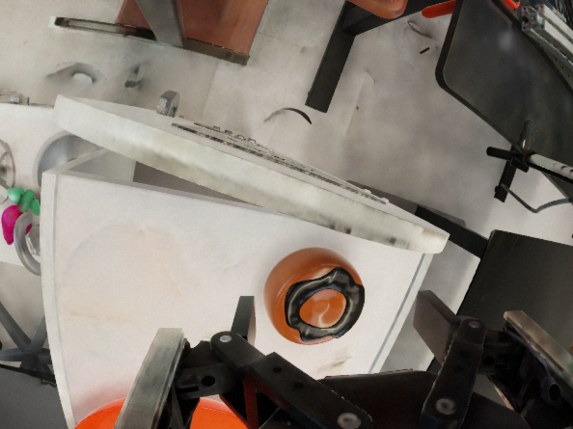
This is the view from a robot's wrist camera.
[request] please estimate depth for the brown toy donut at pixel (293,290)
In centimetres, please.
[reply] 16.5 centimeters
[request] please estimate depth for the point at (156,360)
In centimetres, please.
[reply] 8.6 centimeters
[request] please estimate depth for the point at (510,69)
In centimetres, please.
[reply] 33.5 centimeters
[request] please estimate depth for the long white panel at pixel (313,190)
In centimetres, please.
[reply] 12.5 centimeters
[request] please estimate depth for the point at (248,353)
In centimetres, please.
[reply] 9.9 centimeters
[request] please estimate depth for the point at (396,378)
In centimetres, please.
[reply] 8.5 centimeters
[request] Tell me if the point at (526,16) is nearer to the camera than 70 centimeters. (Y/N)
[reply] Y
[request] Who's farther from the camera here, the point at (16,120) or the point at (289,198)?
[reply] the point at (16,120)
